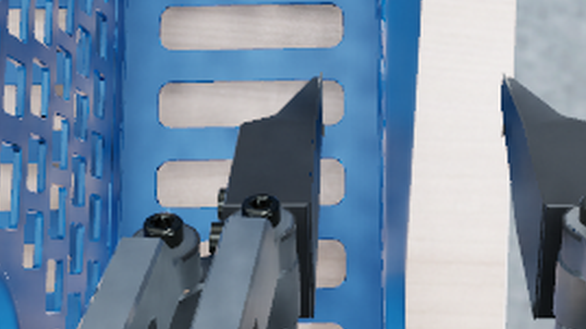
pre-approach gripper alignment for point 129,223 - 79mm left and 88mm down
axial distance tip to point 129,223 - 83mm
